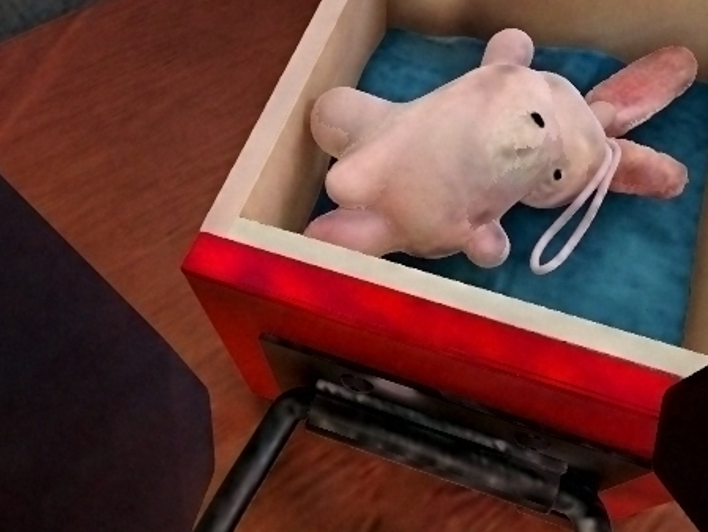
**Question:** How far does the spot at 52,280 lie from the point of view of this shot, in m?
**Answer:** 0.040

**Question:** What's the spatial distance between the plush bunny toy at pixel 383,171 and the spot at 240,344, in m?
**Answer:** 0.054

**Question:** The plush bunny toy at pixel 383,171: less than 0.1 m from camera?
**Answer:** No

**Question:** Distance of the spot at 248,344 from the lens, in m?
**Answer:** 0.145

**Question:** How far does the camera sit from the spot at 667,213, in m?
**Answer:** 0.160

